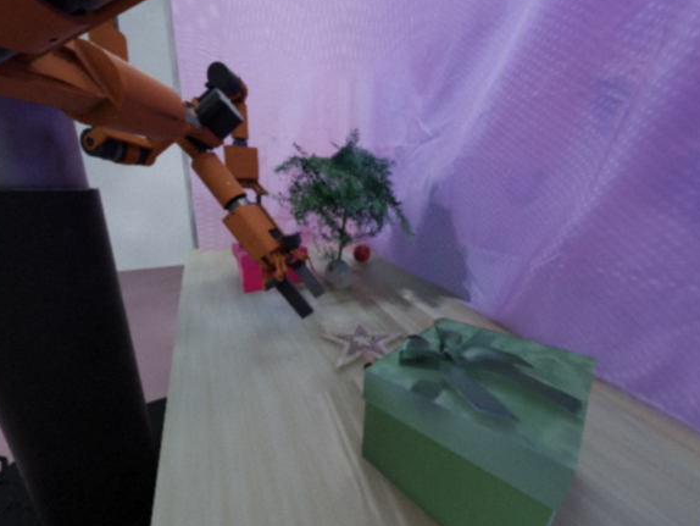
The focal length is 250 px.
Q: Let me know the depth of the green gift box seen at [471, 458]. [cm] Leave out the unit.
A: 17.4
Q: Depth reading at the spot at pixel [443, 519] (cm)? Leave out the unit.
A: 20.3
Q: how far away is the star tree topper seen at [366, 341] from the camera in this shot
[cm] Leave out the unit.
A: 41.6
